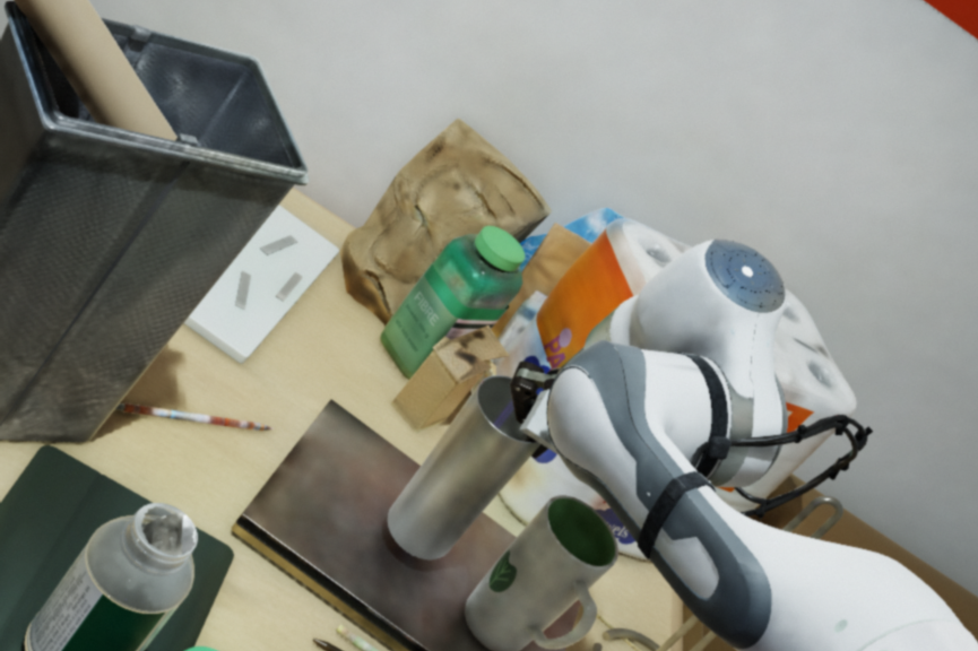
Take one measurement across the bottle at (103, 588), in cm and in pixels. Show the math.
Physical size ~ 7.8 cm
Edge pixels: (71, 566), (160, 628)
Size in pixels = sqrt((160 - 71)**2 + (628 - 566)**2) = 108 px
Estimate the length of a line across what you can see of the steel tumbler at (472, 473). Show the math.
Physical size ~ 7.4 cm
Edge pixels: (434, 447), (498, 492)
Size in pixels = sqrt((498 - 434)**2 + (492 - 447)**2) = 78 px
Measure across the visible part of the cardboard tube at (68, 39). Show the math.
Physical size ~ 4.4 cm
Edge pixels: (49, 52), (100, 19)
Size in pixels = sqrt((100 - 49)**2 + (52 - 19)**2) = 61 px
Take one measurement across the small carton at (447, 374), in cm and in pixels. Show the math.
Physical size ~ 14.0 cm
Edge pixels: (401, 416), (493, 334)
Size in pixels = sqrt((493 - 401)**2 + (416 - 334)**2) = 123 px
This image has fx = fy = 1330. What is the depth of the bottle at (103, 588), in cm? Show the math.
Depth = focal length * physical size / size in pixels = 1330 * 7.8 / 108 = 96.1 cm
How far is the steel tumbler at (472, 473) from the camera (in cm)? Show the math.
Depth = focal length * physical size / size in pixels = 1330 * 7.4 / 78 = 126.2 cm
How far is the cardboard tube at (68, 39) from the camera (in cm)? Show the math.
Depth = focal length * physical size / size in pixels = 1330 * 4.4 / 61 = 95.9 cm
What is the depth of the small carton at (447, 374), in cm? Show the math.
Depth = focal length * physical size / size in pixels = 1330 * 14.0 / 123 = 151.4 cm
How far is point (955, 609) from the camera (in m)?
1.834
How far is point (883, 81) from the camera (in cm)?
162.3
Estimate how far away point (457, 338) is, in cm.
150.3
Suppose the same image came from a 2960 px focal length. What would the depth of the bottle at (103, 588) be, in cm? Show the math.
Depth = focal length * physical size / size in pixels = 2960 * 7.8 / 108 = 213.8 cm
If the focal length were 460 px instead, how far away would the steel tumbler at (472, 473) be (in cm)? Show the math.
Depth = focal length * physical size / size in pixels = 460 * 7.4 / 78 = 43.6 cm
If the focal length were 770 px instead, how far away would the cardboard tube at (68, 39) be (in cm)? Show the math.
Depth = focal length * physical size / size in pixels = 770 * 4.4 / 61 = 55.5 cm
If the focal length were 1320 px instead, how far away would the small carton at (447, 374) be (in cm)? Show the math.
Depth = focal length * physical size / size in pixels = 1320 * 14.0 / 123 = 150.2 cm
